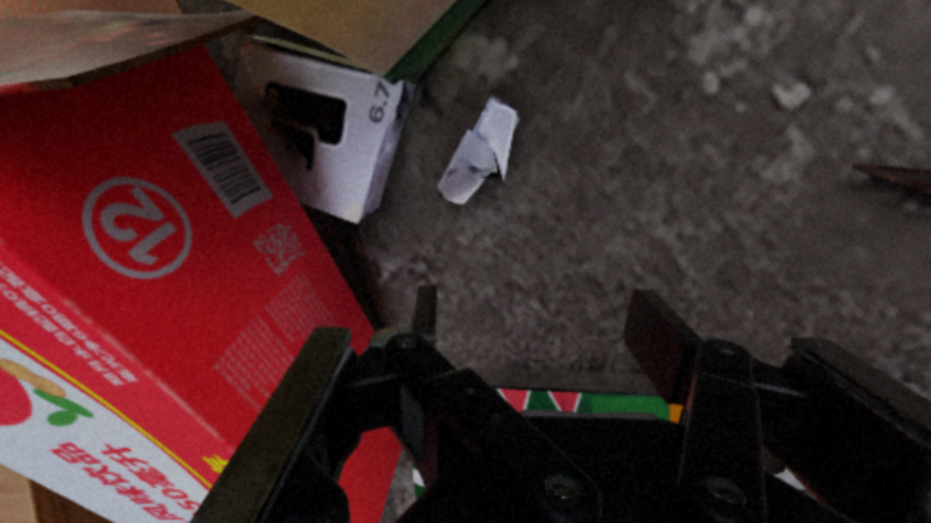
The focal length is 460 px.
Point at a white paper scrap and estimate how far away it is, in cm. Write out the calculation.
Position in the image: (499, 125)
Opposite edges: (460, 142), (507, 167)
Size in the image = sqrt((507 - 460)**2 + (167 - 142)**2) = 53 px
Real size ~ 3.7 cm
Distance from the camera = focal length * real size / size in the image = 460 * 3.7 / 53 = 32.1 cm
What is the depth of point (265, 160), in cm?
27.7
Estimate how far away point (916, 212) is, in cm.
27.9
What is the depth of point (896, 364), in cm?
29.7
